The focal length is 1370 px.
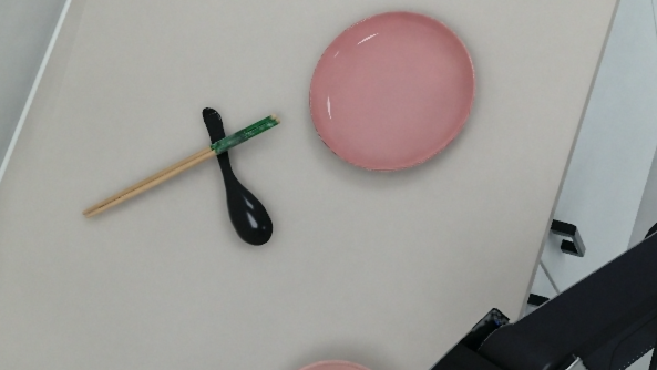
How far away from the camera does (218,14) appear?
1.477 meters

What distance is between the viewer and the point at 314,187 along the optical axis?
4.552 ft

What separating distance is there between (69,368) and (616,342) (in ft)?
2.162

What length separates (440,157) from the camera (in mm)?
1358

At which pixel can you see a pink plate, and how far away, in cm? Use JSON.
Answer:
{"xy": [391, 94], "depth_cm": 138.7}

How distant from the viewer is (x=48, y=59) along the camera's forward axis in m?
1.523

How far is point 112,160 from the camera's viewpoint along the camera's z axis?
1.463 metres

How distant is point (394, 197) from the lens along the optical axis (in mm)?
1359

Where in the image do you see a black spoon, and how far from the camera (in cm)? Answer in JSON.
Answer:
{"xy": [246, 214], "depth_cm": 137.1}

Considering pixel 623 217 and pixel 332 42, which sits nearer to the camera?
pixel 332 42

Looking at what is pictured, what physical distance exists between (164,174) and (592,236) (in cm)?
55.1

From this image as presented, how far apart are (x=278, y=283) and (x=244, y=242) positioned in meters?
0.059

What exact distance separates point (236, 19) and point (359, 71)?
15.8 cm

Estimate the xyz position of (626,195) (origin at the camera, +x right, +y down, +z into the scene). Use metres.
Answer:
(0.401, 0.014, 1.842)

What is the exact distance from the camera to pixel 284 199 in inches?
54.84

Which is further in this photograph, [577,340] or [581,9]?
[581,9]

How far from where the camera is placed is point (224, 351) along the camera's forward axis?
1364 mm

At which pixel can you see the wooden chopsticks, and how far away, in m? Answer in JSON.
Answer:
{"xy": [260, 129], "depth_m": 1.393}

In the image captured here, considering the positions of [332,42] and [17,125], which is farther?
[17,125]

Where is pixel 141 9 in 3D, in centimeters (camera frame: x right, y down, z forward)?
(-20.7, -19.4, 150.8)
